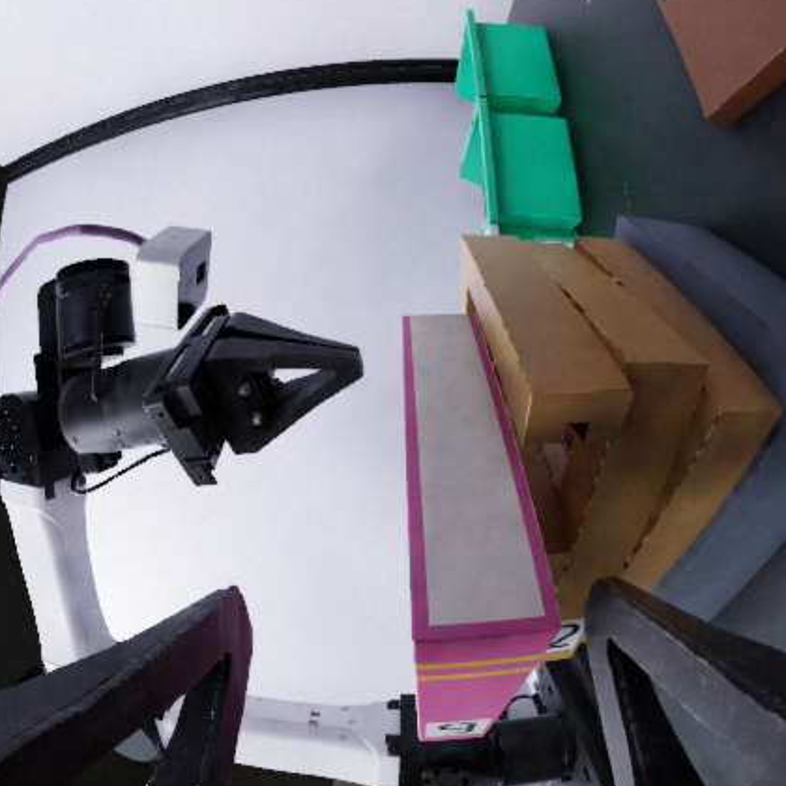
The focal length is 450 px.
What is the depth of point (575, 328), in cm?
10.8
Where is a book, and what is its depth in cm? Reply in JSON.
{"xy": [494, 648], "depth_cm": 7.2}
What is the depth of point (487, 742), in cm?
29.9
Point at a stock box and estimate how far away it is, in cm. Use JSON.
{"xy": [766, 506], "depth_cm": 11.2}
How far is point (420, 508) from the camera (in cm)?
8.9
